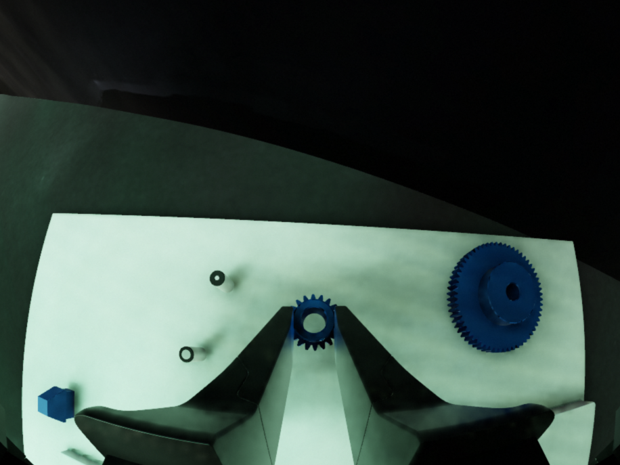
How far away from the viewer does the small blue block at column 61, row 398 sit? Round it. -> 5in
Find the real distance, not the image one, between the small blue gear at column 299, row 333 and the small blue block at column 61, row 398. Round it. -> 6in
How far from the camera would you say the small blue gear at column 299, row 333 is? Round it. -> 4in
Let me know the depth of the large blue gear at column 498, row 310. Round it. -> 5in
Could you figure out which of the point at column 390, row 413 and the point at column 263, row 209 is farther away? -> the point at column 263, row 209
